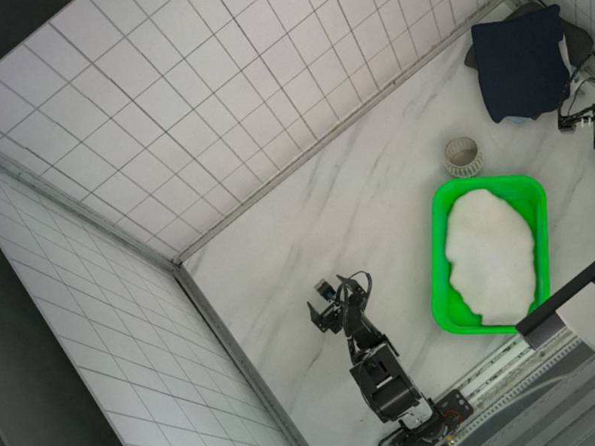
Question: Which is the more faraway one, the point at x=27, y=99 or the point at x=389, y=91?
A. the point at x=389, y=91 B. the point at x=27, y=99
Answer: A. the point at x=389, y=91

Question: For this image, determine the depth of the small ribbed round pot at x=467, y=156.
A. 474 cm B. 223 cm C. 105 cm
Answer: B. 223 cm

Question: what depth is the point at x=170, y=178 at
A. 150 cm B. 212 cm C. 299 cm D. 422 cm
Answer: B. 212 cm

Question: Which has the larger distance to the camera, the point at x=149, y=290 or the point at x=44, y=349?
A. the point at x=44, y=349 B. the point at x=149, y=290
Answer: B. the point at x=149, y=290

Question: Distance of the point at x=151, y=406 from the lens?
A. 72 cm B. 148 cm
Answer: B. 148 cm

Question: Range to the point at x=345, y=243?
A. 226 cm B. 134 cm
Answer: A. 226 cm

